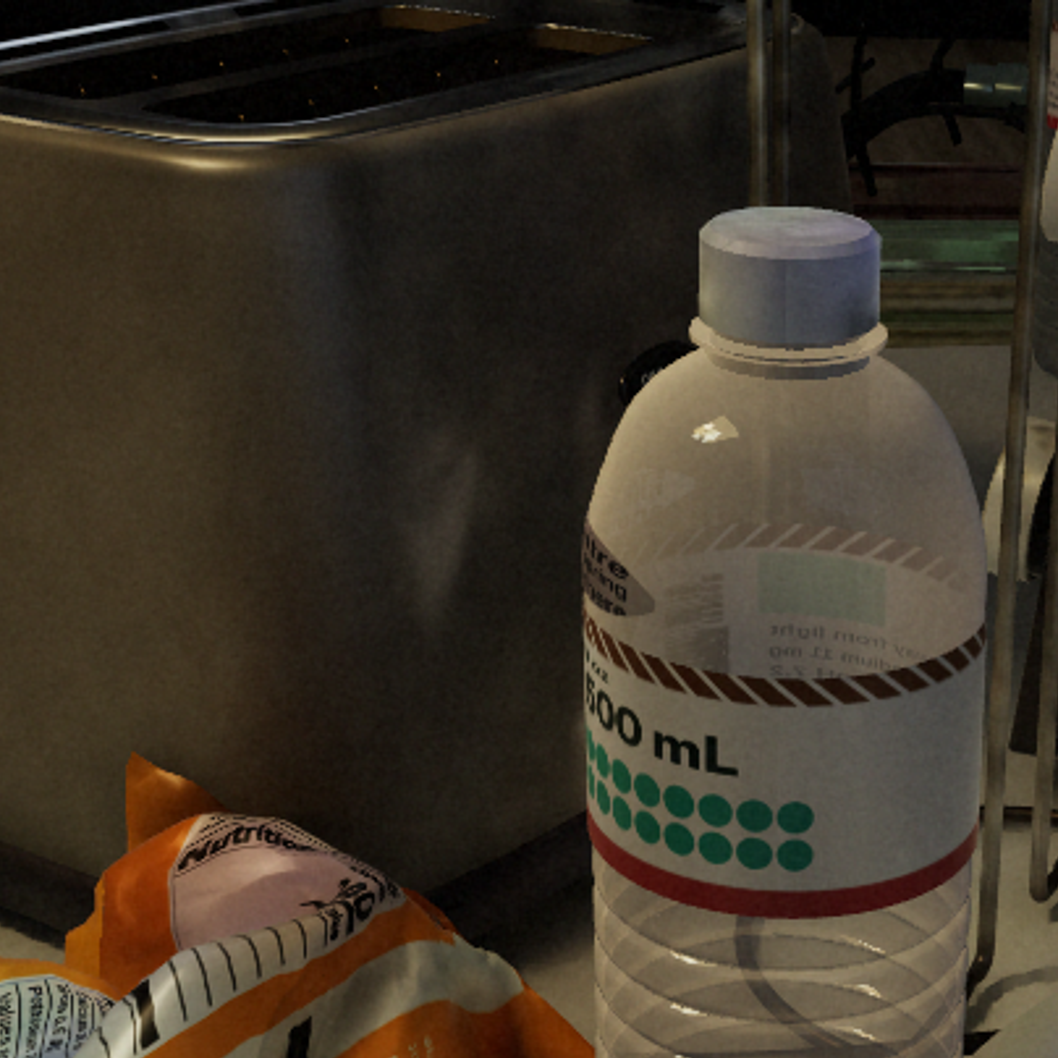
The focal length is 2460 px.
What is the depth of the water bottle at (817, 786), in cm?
38.3
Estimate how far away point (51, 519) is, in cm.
50.4
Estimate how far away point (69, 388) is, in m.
0.49
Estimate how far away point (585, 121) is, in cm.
53.2
